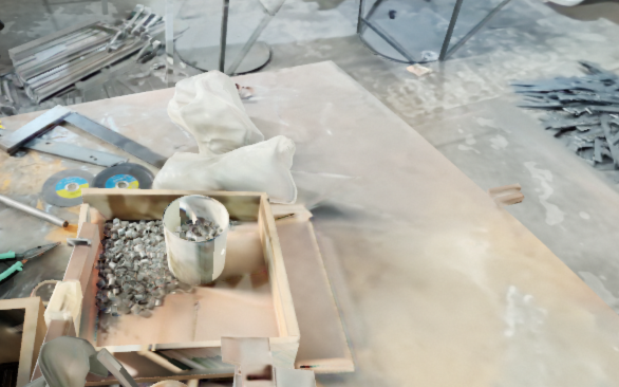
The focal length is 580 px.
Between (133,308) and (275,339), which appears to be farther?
(133,308)

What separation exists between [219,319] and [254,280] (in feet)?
0.302

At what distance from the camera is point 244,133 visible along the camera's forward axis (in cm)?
108.8

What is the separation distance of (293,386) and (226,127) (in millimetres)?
644

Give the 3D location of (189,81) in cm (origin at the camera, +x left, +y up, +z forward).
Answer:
(23.6, 21.9, 111.4)

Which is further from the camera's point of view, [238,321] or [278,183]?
[278,183]

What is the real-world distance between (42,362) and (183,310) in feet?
1.747

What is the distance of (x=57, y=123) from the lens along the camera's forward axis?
3.720ft

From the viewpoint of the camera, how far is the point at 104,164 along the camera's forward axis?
3.507ft

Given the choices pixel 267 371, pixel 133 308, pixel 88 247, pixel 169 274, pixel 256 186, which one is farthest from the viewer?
pixel 256 186

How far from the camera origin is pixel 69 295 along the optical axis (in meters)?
0.655

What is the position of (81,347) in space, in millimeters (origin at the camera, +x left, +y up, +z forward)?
(138, -93, 343)

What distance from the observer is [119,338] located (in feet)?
2.658

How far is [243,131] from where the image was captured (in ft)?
3.563

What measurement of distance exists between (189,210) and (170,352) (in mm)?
243

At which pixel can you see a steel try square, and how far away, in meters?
(10, 141), 1.056 meters

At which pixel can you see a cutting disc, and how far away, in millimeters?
(59, 198), 992 millimeters

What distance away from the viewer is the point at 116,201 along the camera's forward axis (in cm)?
93.7

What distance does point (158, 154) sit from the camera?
111.3 centimetres
